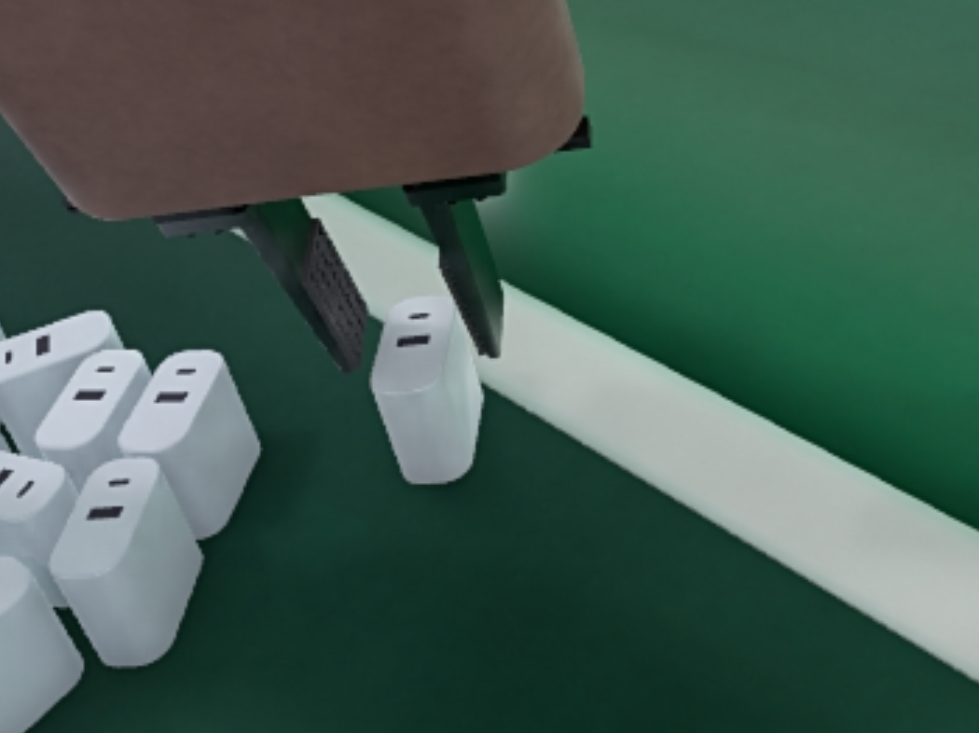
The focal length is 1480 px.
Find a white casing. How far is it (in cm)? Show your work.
Position in the image: (110, 591)
Edges: (86, 482), (169, 648)
Size in pixels = sqrt((169 - 86)^2 + (648 - 482)^2) = 186 px
Real size: about 5.6 cm
Distance from the camera = focal length * real size / size in pixels = 1480 * 5.6 / 186 = 44.6 cm
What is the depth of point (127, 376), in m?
0.494
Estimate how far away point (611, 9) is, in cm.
72.7
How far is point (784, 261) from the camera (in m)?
0.541
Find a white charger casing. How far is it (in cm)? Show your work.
Position in the image: (434, 359)
Edges: (400, 302), (454, 477)
Size in pixels = sqrt((454 - 400)^2 + (477 - 302)^2) = 183 px
Real size: about 6.0 cm
Distance from the camera = focal length * real size / size in pixels = 1480 * 6.0 / 183 = 48.5 cm
